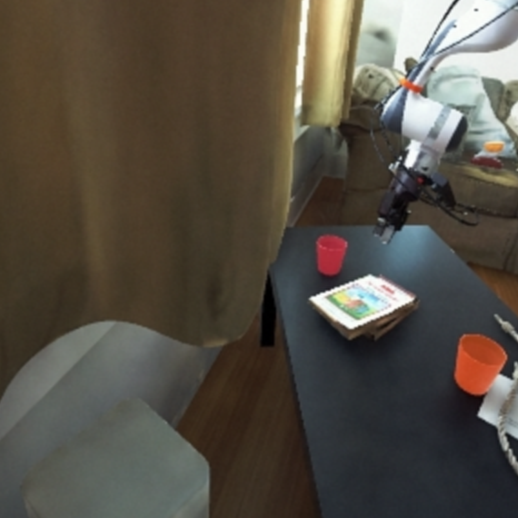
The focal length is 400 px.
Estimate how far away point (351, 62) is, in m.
1.458
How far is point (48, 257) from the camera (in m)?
0.400
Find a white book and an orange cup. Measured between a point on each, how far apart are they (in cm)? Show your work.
White book: at (362, 300), depth ≈ 89.6 cm
Orange cup: at (469, 368), depth ≈ 70.2 cm
Difference across the image ≈ 15.8 cm
Depth difference = 89.6 − 70.2 = 19.4 cm
Distance = √(difference across the image² + depth difference²) = √(15.8² + 19.4²) = 25.0 cm
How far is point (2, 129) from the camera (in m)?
0.333
